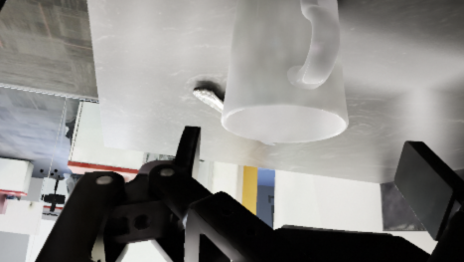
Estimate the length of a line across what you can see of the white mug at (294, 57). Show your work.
Actual span ≈ 6.3 cm
Edge pixels: (229, 57), (341, 57)
Span in the image = 341 − 229 = 112 px
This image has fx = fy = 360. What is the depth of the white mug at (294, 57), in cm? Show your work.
Depth = focal length × actual span ÷ span in the image = 360 × 6.3 ÷ 112 = 20.2 cm
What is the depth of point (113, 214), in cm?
10.8
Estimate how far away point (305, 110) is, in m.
0.24
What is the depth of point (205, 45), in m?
0.30
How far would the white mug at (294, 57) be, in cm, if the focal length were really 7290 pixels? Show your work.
Depth = focal length × actual span ÷ span in the image = 7290 × 6.3 ÷ 112 = 410.1 cm
